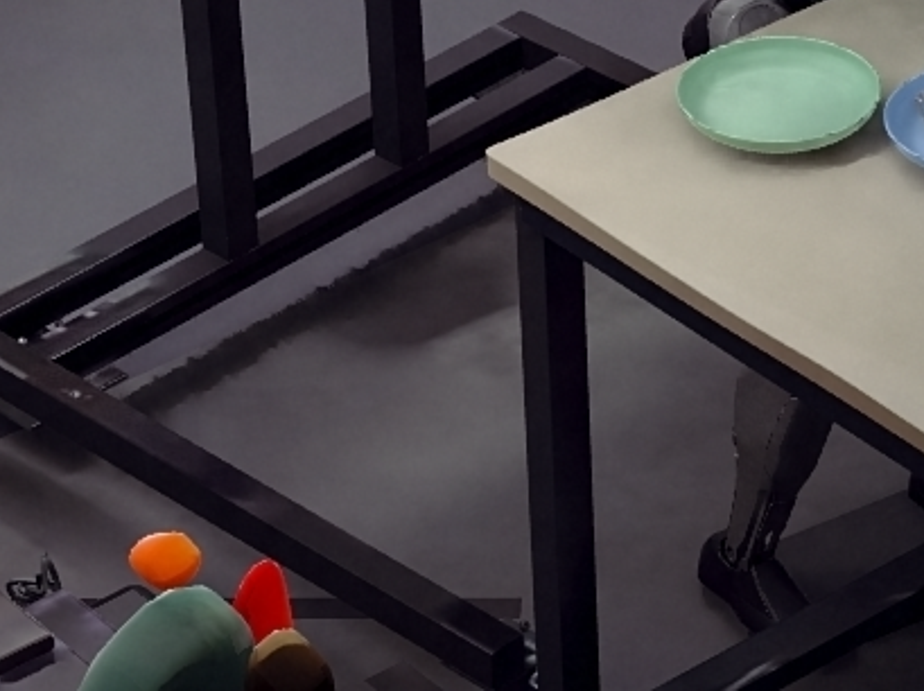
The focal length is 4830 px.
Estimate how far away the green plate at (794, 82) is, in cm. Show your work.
Real size ~ 19.0 cm
Opposite edges: (676, 94), (880, 94)
Size in the image = 880 - 676 = 204 px
Depth = focal length * real size / size in the image = 4830 * 19.0 / 204 = 449.9 cm
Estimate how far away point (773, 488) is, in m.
5.01
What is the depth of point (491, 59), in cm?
592.5
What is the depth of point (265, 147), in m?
5.76
